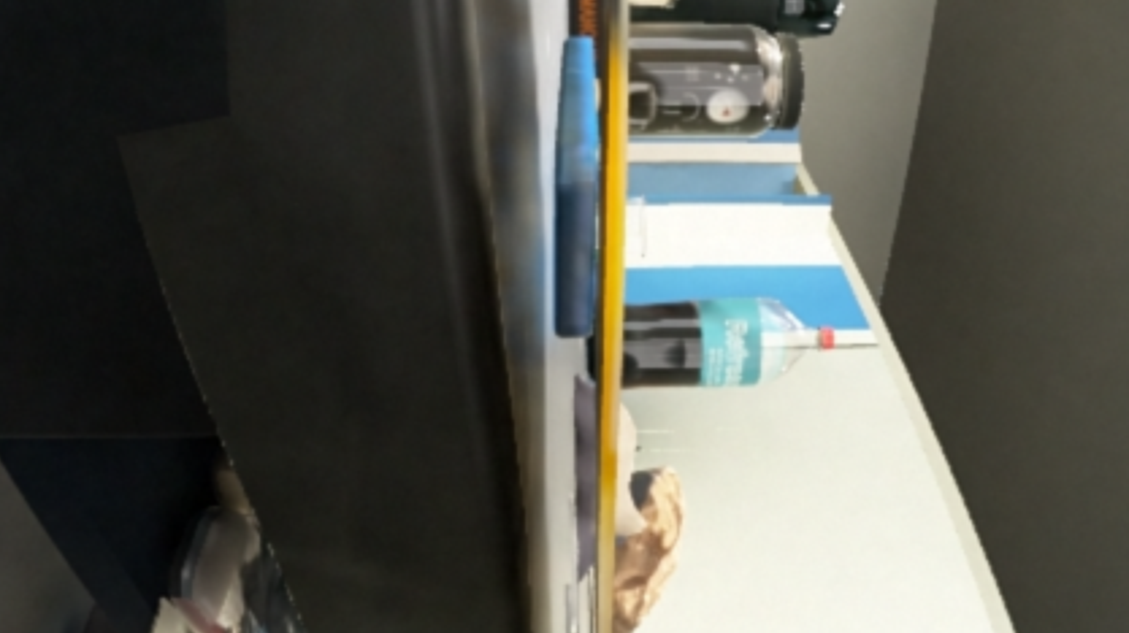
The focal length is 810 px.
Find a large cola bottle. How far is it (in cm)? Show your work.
Location: (656, 347)
Opposite edges: (718, 297), (720, 386)
Size in the image = sqrt((720 - 718)**2 + (386 - 297)**2) = 89 px
Actual size ~ 11.2 cm
Depth = focal length * actual size / size in the image = 810 * 11.2 / 89 = 101.9 cm
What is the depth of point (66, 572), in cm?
139.9
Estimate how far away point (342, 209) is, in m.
0.07
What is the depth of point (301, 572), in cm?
10.9
